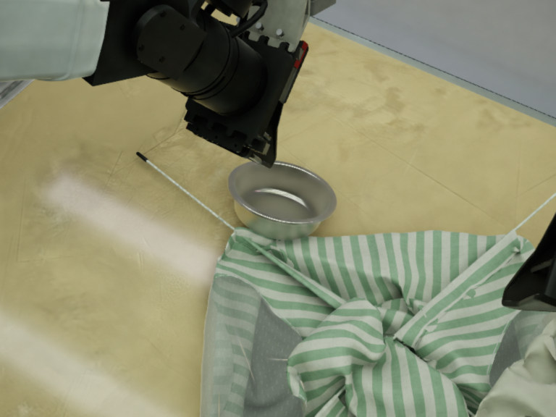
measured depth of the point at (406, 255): 649 mm.
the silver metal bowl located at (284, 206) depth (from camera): 711 mm.
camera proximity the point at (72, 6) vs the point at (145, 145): The point at (72, 6).
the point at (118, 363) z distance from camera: 604 mm.
